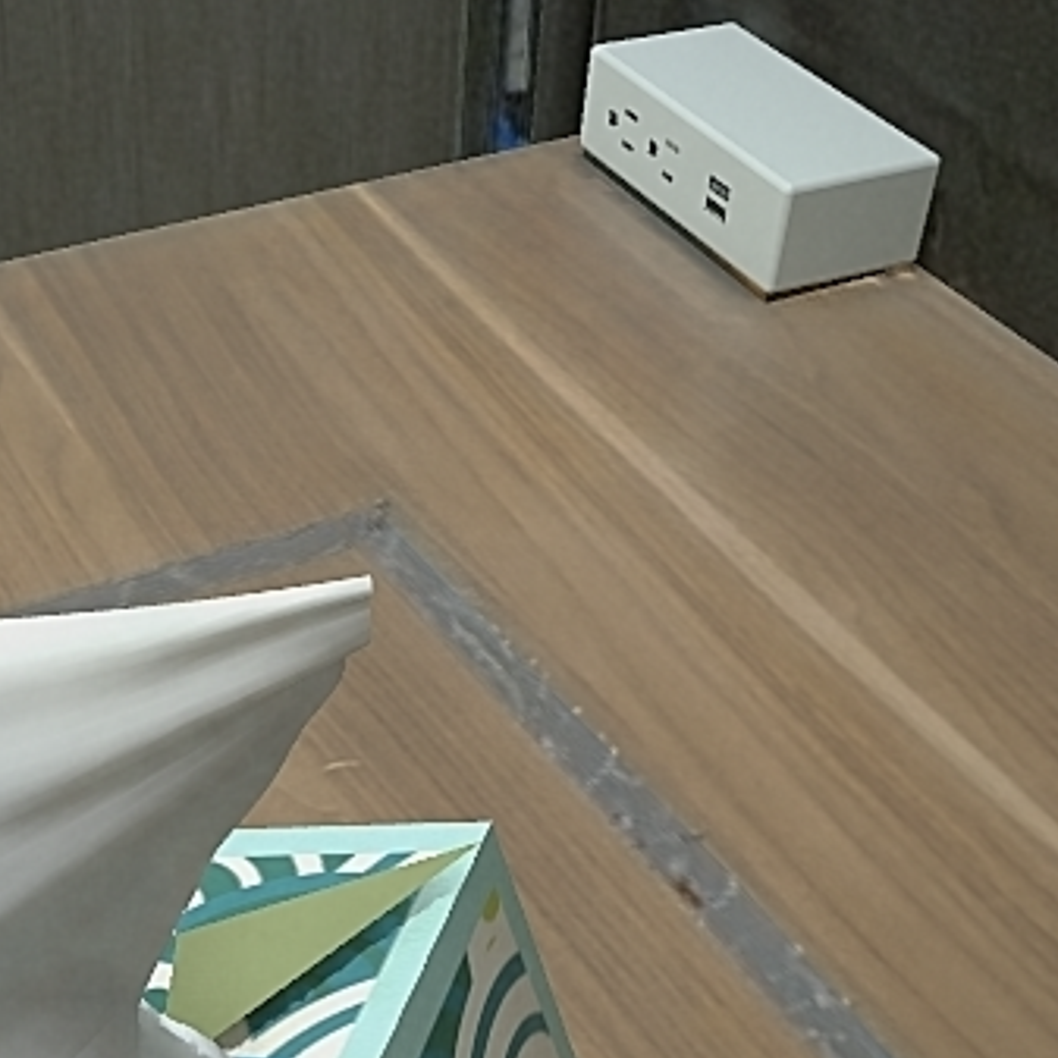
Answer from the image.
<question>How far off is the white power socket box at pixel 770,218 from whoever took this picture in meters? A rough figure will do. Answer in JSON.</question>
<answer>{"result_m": 0.74}</answer>
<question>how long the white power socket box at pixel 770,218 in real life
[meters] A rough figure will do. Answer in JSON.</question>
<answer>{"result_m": 0.16}</answer>
